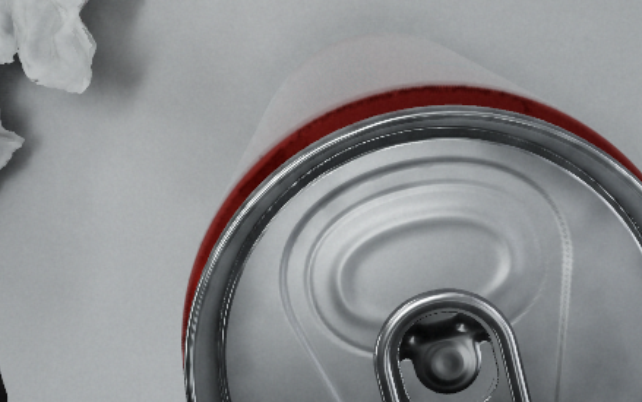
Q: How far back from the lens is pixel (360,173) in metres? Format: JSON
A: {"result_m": 0.110}
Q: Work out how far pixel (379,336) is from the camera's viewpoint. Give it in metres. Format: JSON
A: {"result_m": 0.112}
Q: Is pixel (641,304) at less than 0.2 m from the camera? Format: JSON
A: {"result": true}
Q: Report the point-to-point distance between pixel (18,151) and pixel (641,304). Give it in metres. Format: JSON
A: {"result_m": 0.177}
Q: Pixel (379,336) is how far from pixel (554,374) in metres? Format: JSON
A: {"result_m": 0.019}
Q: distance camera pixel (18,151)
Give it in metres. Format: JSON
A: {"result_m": 0.255}
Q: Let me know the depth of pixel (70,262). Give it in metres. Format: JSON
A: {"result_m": 0.260}
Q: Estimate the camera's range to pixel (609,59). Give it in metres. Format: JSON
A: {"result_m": 0.250}
